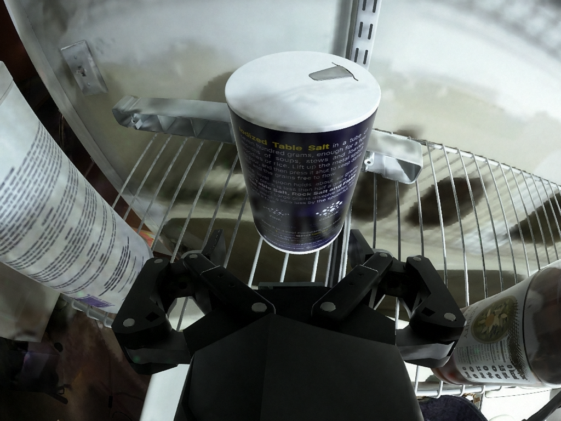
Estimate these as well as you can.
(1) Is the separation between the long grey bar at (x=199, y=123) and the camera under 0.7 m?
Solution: yep
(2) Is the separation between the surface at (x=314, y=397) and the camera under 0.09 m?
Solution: yep
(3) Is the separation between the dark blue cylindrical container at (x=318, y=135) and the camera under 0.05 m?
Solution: nope
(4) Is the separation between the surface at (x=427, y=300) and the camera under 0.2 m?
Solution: yep
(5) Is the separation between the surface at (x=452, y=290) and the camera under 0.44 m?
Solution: nope
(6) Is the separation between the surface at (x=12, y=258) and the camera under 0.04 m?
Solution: nope
